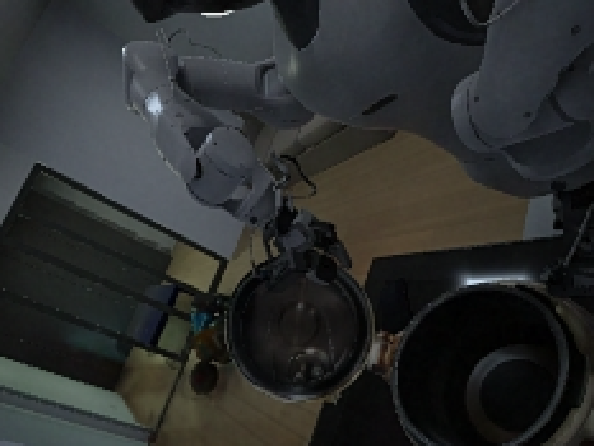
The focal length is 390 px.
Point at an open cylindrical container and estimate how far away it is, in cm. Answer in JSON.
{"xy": [511, 347], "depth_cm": 62.3}
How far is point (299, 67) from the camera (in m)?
0.630
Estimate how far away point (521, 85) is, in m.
0.308
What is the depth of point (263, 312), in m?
0.757
